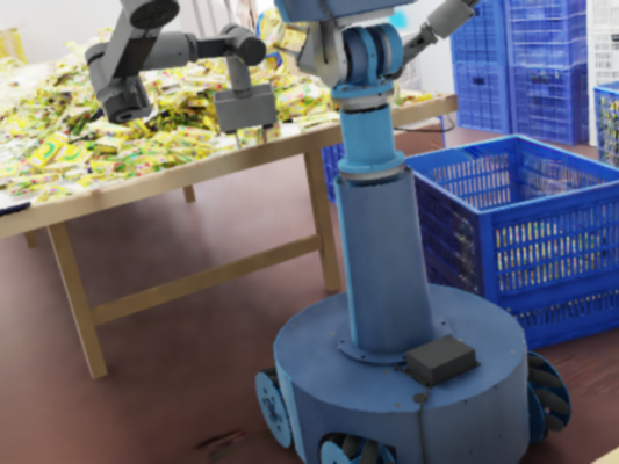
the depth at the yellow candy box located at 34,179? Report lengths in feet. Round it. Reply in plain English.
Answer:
It's roughly 6 ft from the lens.
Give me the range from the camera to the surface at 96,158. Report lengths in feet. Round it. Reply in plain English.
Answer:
That's 6 ft.
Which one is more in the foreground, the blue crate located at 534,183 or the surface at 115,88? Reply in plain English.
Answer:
The surface at 115,88 is closer to the camera.
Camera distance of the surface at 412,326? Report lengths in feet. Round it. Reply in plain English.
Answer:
I'd say 5 ft.
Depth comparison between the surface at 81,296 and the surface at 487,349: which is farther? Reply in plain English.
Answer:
The more distant is the surface at 81,296.
